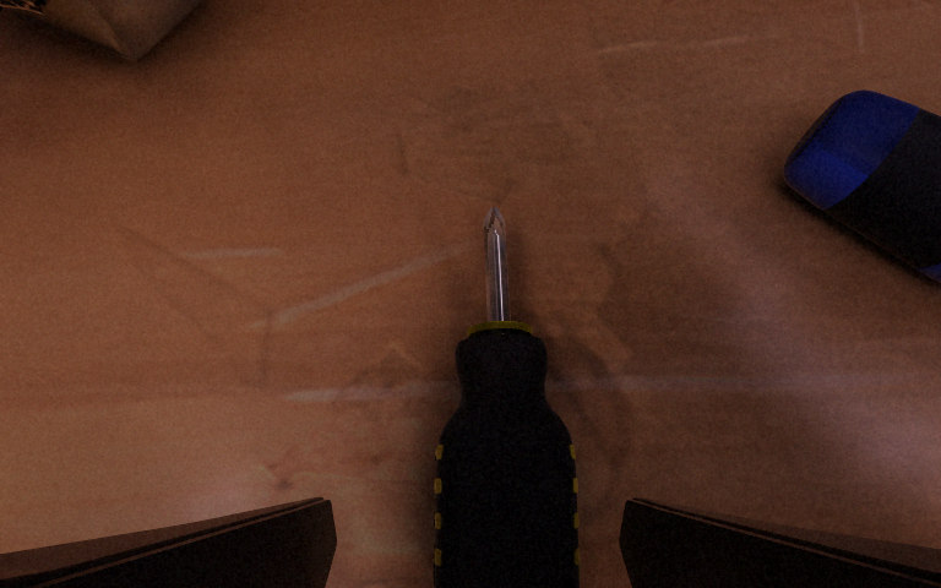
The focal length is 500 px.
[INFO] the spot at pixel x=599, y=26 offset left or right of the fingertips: 5 cm to the right
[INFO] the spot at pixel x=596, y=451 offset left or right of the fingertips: 3 cm to the right
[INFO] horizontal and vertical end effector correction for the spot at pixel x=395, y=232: 3 cm to the left / 3 cm up
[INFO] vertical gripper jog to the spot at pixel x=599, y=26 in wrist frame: 9 cm up
